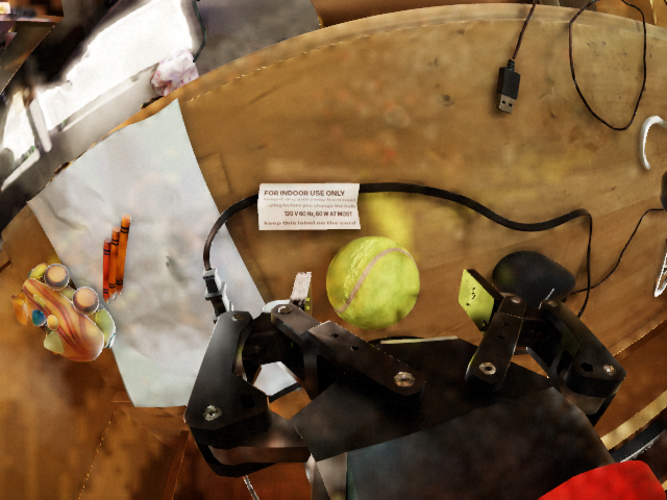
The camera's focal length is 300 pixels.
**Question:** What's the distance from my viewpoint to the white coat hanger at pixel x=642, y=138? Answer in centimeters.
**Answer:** 15.9 cm

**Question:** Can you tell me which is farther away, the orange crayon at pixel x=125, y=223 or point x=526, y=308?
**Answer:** The orange crayon at pixel x=125, y=223

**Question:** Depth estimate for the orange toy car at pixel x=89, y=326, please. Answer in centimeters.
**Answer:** 21.9 cm

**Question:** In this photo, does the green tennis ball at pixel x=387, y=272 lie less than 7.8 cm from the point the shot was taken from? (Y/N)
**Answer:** N

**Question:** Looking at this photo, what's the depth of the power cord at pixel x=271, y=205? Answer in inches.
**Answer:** 6.9 in

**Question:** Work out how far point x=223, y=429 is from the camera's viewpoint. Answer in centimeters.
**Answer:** 6.0 cm

